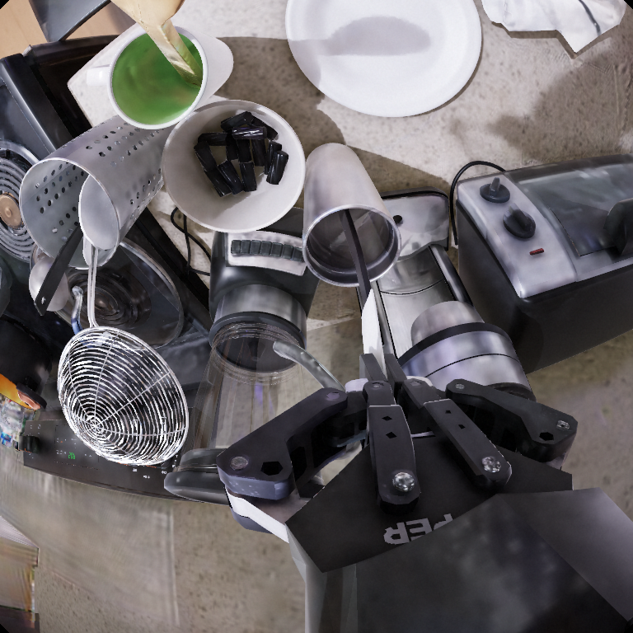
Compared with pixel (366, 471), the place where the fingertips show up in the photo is higher.
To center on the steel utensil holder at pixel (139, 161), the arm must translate left.
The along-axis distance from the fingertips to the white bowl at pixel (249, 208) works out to 22.4 centimeters.
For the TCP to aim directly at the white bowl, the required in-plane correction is 11.5 centimeters to the left and 11.3 centimeters up.
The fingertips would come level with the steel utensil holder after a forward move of 10.5 centimeters.
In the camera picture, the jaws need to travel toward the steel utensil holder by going up.
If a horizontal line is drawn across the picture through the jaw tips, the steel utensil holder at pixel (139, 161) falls above it.
